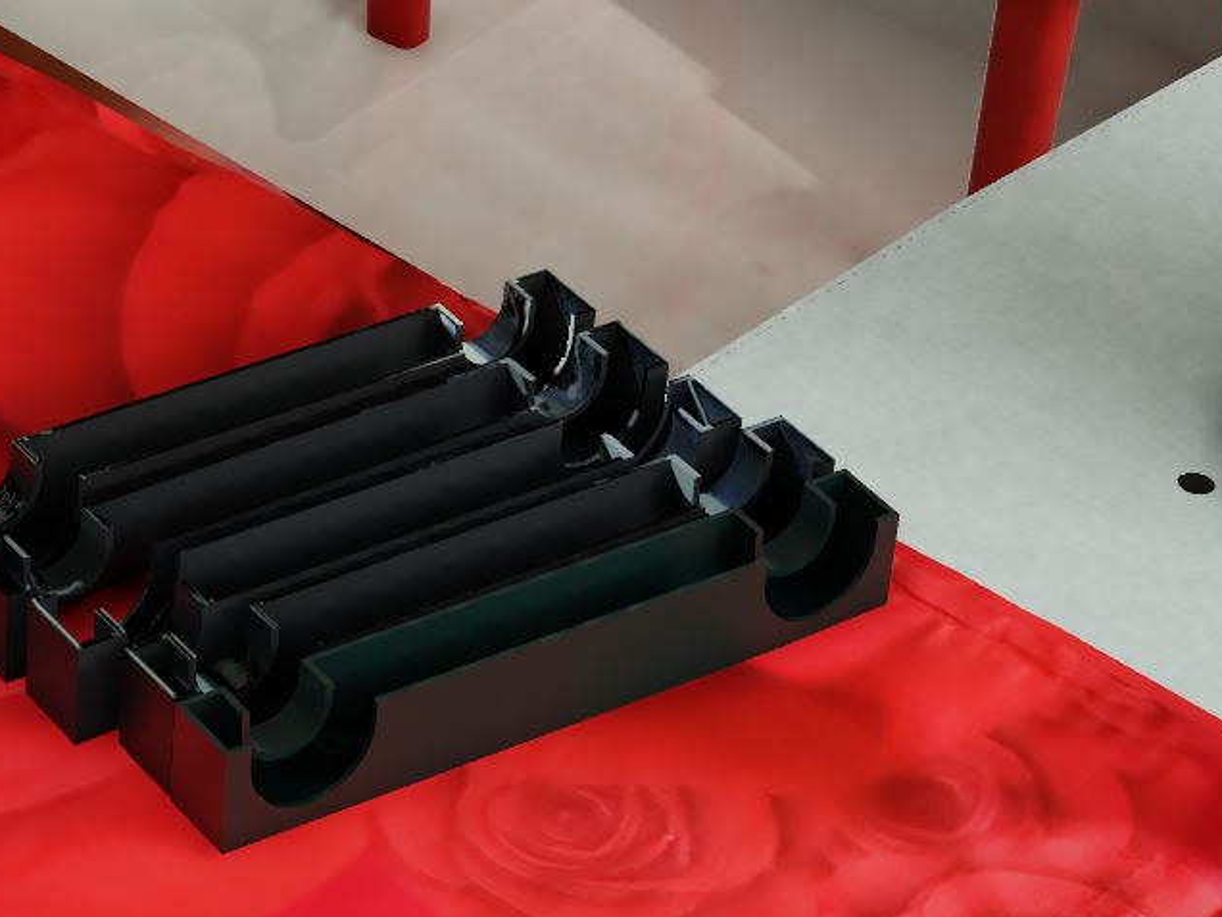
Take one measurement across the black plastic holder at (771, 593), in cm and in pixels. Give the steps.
True size ≈ 3.7 cm
Edges: (508, 586), (561, 728)
Apparent size = sqrt((561 - 508)^2 + (728 - 586)^2) = 152 px
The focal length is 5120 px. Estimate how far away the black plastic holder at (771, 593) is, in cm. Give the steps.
Depth = focal length * true size / apparent size = 5120 * 3.7 / 152 = 124.6 cm
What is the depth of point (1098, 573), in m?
1.629
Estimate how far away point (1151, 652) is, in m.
1.597
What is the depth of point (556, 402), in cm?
132.1
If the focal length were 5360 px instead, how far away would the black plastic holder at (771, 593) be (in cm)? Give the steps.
Depth = focal length * true size / apparent size = 5360 * 3.7 / 152 = 130.5 cm
